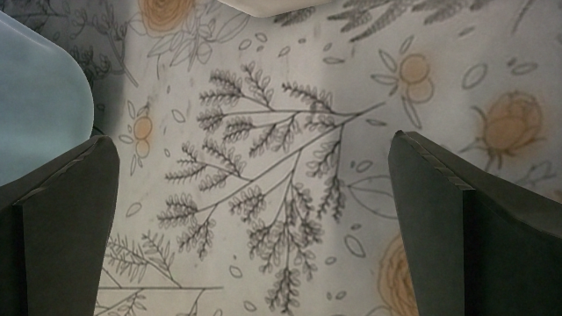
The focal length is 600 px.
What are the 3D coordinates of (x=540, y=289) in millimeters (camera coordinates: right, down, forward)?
(35, 18, 81)

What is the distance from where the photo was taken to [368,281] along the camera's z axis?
209 millimetres

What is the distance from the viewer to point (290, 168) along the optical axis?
234 millimetres

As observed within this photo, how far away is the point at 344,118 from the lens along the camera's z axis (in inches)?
8.70

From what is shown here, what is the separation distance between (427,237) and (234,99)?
14.5cm

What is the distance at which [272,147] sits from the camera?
9.43 inches

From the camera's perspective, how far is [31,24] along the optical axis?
35.5 cm

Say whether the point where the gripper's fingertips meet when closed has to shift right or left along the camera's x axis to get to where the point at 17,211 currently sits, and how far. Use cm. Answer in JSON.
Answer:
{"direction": "left", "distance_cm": 3.7}

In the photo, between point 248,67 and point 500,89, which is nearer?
point 500,89

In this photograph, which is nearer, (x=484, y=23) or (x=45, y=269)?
(x=45, y=269)

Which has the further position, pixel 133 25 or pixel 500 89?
pixel 133 25

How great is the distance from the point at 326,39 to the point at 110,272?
0.156 metres

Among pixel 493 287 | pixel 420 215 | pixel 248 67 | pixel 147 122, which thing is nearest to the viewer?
pixel 493 287

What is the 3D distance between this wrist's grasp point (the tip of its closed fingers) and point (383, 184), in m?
0.078

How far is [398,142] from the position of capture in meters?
0.144

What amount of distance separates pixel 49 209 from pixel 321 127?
133 millimetres

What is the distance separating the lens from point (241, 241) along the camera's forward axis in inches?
9.64

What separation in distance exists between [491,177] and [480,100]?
0.089 metres

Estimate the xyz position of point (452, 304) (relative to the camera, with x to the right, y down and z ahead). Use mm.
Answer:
(32, 27, 111)

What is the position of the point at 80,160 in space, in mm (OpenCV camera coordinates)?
(-42, 0, 124)

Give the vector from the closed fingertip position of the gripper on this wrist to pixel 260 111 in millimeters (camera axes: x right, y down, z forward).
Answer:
(-3, -12, 100)

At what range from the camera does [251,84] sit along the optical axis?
0.249 m

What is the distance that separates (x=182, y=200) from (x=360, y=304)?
97 millimetres

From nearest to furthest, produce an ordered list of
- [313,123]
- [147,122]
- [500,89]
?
[500,89], [313,123], [147,122]

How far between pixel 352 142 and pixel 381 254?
41 millimetres

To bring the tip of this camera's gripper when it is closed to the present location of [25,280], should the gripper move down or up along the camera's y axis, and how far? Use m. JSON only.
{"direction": "down", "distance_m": 0.028}

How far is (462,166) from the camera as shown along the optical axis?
116 mm
